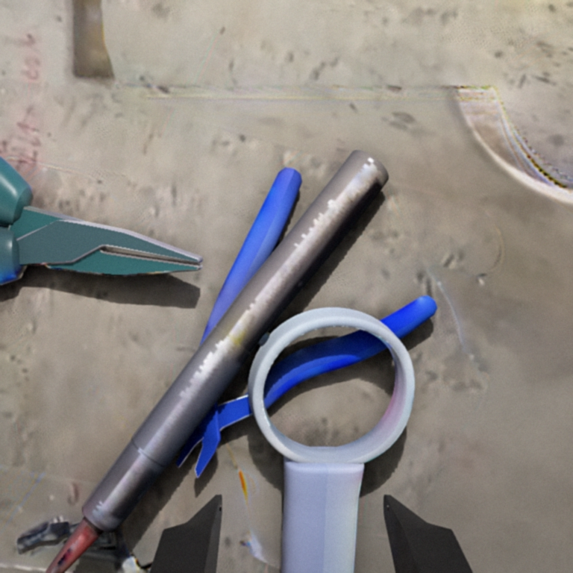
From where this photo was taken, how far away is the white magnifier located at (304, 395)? 23.6 cm
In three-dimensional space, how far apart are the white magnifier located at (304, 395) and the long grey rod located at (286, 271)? 4.8 cm
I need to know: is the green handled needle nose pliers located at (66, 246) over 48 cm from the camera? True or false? False
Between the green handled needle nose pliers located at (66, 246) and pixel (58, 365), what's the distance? 5.0 cm
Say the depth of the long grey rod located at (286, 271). 23.0 cm
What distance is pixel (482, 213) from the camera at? 25.9 cm
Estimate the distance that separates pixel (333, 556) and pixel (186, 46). 20.7 cm
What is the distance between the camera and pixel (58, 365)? 24.5 cm
